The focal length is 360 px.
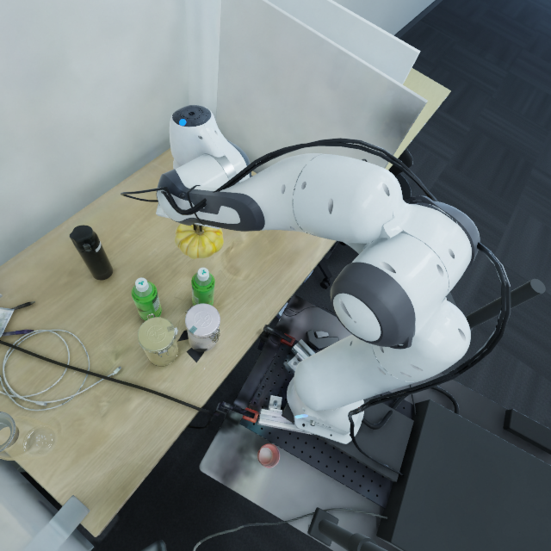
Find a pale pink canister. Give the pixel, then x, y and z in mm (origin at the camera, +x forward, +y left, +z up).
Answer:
(206, 329), at (940, 182, -142)

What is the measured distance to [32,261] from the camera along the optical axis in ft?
3.654

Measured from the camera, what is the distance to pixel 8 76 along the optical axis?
0.869m

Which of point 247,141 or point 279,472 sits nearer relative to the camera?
point 279,472

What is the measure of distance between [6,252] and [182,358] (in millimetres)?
709

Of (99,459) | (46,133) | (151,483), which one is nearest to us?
(99,459)

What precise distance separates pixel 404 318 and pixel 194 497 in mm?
1553

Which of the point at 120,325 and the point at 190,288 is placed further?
the point at 190,288

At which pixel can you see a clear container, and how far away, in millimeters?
(43, 440), 815 millimeters

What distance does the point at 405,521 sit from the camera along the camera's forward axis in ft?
2.881

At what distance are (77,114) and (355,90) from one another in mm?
835

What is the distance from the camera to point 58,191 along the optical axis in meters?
1.213

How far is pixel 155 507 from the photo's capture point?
1.498 meters

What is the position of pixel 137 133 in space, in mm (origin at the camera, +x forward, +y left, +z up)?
(1356, 525, 538)

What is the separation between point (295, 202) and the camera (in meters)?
0.457

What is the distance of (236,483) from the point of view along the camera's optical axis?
93.6cm

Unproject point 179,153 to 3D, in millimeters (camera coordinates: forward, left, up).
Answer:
(662, 178, 226)

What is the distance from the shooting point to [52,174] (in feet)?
3.764

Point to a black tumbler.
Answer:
[95, 260]

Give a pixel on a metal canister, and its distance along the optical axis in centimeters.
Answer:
(159, 343), 90.3 centimeters

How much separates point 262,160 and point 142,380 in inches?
30.51
